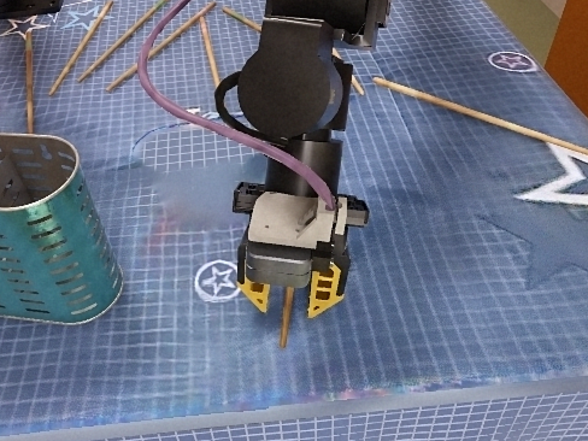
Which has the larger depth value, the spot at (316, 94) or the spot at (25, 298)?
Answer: the spot at (25, 298)
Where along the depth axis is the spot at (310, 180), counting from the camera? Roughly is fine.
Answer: about 33 centimeters
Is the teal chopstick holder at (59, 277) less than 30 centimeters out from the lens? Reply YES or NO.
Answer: NO
